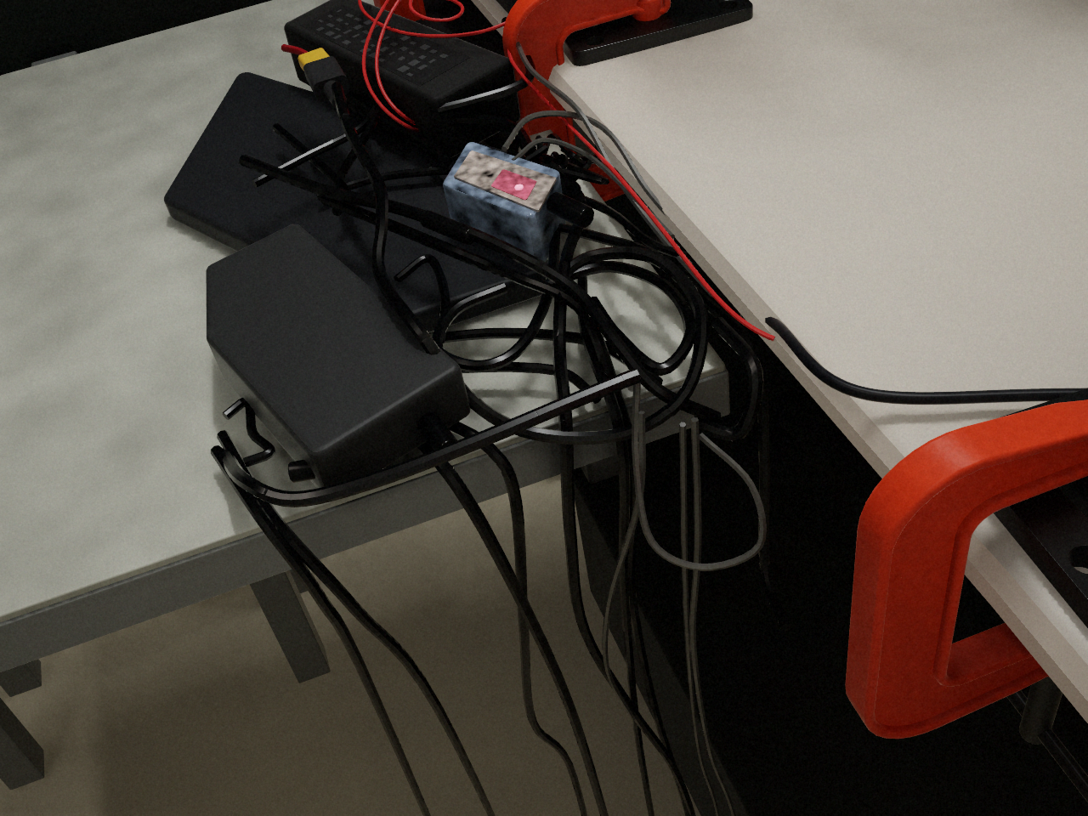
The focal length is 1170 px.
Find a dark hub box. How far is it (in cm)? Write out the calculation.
Location: (326, 348)
Edges: (254, 412), (385, 300)
Apparent span = √((385 - 254)² + (412 - 300)²) = 172 px
Real span ≈ 7.2 cm
Depth = focal length · real span / apparent span = 1170 · 7.2 / 172 = 49.0 cm
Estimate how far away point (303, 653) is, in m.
1.195
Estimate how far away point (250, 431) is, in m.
0.480
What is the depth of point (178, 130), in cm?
72.0
